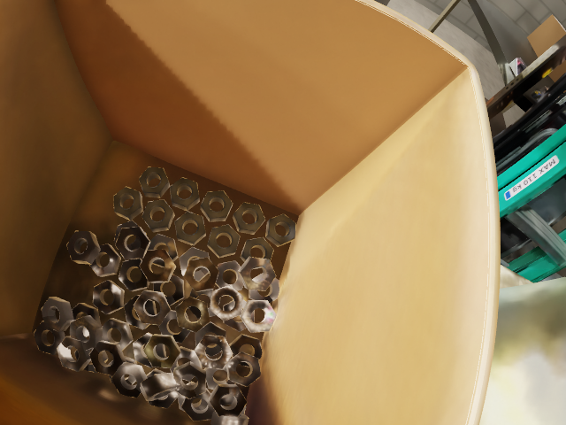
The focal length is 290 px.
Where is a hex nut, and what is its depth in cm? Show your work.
Location: (201, 288)
Opposite edges: (198, 258), (204, 290)
Apparent size = √((204 − 198)² + (290 − 258)²) = 33 px
Real size ≈ 1.3 cm
Distance from the camera = focal length × real size / apparent size = 290 × 1.3 / 33 = 11.4 cm
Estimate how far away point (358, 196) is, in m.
0.081
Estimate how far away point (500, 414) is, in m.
0.064
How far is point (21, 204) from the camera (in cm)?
7.4
